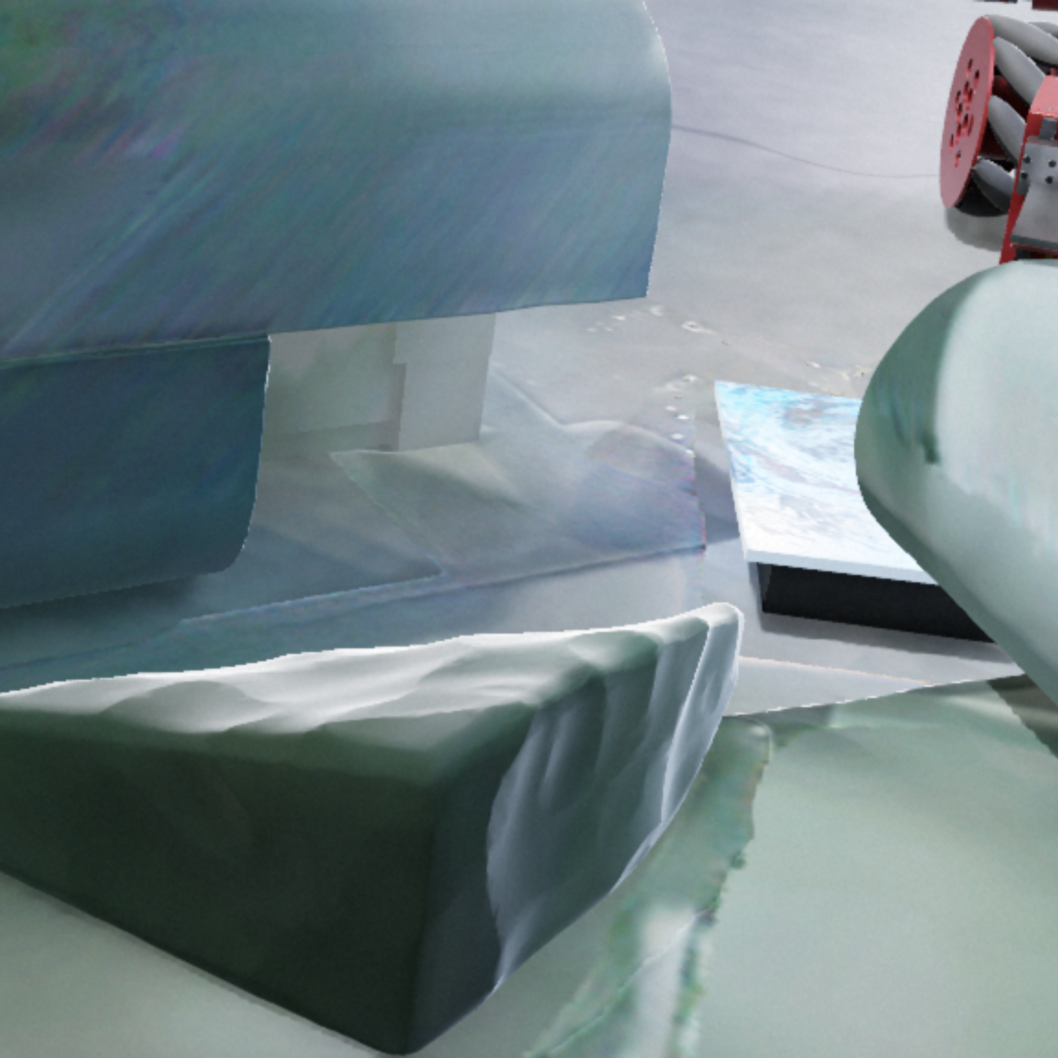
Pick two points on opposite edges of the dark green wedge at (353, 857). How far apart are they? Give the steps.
Physical size ≈ 13.6 cm
Edge pixels: (329, 650), (377, 1050)
Size in pixels = √((377 - 329)² + (1050 - 650)²) = 403 px
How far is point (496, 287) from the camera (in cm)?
101.9
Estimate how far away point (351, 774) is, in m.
0.573
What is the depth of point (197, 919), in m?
0.624
